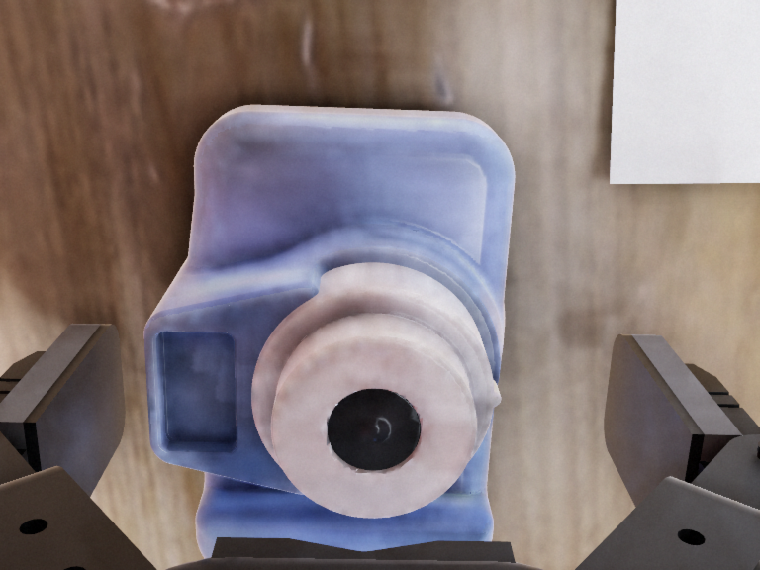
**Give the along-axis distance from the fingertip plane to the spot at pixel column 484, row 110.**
1.1 cm

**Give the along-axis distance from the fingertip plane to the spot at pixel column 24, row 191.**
0.9 cm

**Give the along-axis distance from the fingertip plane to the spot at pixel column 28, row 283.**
0.9 cm

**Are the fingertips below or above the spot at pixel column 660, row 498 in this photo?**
above

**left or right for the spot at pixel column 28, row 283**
left

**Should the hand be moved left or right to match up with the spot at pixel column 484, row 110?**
right

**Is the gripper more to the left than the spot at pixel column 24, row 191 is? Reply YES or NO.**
NO

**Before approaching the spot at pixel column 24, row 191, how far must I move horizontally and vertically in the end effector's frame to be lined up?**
left by 6.1 cm; up by 3.0 cm

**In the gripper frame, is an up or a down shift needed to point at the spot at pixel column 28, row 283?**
up

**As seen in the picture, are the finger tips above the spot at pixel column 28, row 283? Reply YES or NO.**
NO

